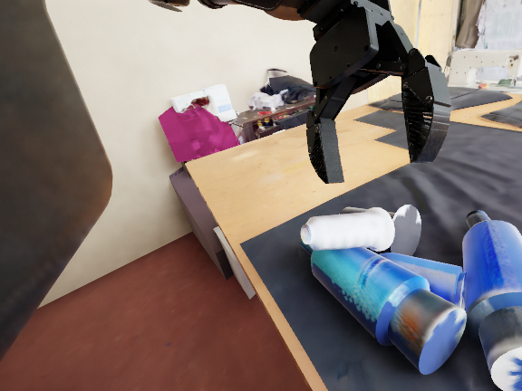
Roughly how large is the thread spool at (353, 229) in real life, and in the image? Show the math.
Real size ~ 12.3 cm
Edges: (301, 229), (395, 229)
Apparent size = 395 - 301 = 94 px
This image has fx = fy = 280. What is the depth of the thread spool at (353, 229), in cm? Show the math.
Depth = focal length * real size / apparent size = 280 * 12.3 / 94 = 36.6 cm
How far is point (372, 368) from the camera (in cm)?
28.9
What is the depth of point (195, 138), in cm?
178.7
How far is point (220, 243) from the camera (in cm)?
166.0
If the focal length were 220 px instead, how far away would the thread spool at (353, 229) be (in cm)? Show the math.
Depth = focal length * real size / apparent size = 220 * 12.3 / 94 = 28.8 cm
